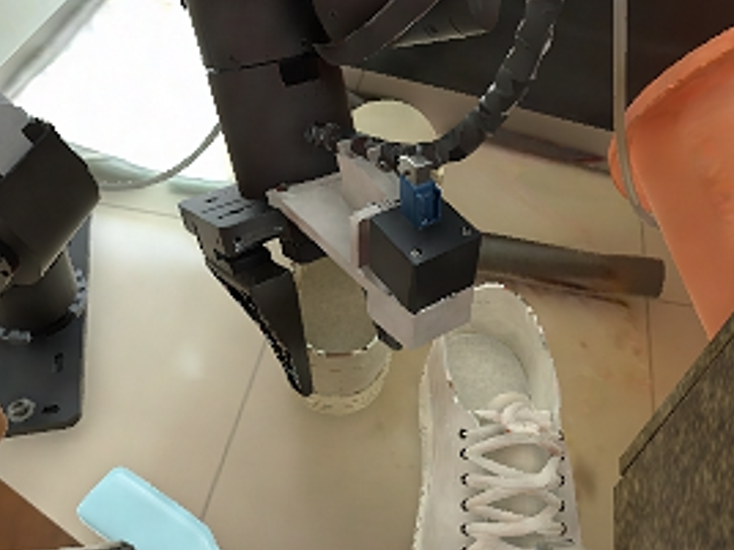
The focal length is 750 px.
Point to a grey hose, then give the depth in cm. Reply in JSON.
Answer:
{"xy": [527, 261], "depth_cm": 60.8}

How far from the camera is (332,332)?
1.736 ft

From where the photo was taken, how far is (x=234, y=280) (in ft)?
1.072

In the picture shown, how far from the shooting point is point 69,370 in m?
0.535

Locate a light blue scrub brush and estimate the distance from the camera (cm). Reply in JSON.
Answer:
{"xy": [132, 513], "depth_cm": 46.2}

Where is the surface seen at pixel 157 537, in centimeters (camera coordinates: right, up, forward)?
(-11.7, -14.9, 45.5)

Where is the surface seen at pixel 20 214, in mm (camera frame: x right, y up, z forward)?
(-194, 36, 444)

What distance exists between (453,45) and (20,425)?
444mm

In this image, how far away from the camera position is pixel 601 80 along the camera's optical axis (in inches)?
25.04

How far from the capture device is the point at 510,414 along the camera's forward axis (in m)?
0.427

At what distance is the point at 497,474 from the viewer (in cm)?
43.5

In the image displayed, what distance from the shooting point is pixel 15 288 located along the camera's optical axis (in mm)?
506

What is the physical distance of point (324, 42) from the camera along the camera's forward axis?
29.7 cm
